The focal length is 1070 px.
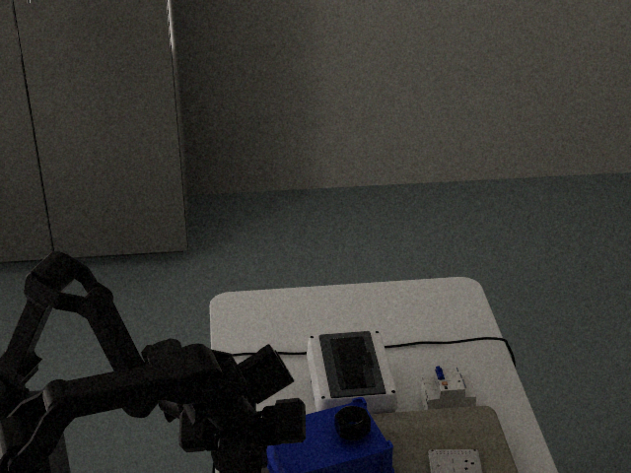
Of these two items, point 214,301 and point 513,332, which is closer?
point 214,301

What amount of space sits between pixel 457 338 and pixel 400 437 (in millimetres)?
390

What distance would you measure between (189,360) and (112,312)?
34.6 centimetres

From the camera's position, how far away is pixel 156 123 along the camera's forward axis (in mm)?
3405

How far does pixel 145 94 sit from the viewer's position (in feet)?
10.983

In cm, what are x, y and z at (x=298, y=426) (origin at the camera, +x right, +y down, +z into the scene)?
(-2.5, 27.2, 153.9)

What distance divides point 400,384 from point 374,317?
22.3cm

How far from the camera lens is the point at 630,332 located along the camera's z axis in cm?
333.8

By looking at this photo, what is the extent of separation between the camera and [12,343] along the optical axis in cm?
182.6

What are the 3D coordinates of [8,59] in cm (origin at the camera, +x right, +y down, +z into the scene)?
(-92.6, -53.4, 324.2)

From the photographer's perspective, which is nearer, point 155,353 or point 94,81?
point 155,353

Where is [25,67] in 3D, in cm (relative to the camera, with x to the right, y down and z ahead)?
(-88.1, -51.3, 326.1)

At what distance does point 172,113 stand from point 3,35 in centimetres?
55.5

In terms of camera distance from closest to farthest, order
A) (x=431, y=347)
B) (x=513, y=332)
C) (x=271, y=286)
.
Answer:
(x=431, y=347)
(x=513, y=332)
(x=271, y=286)

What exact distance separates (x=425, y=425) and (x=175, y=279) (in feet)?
6.014

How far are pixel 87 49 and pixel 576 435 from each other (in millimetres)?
1817

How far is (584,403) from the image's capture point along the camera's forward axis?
3.060m

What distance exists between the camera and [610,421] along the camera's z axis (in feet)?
9.832

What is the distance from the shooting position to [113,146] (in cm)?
343.2

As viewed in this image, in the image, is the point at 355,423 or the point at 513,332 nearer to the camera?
the point at 355,423

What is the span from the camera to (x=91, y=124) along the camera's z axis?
3383mm

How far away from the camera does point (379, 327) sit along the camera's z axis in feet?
7.372

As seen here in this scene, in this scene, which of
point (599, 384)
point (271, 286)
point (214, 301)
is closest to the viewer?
point (214, 301)
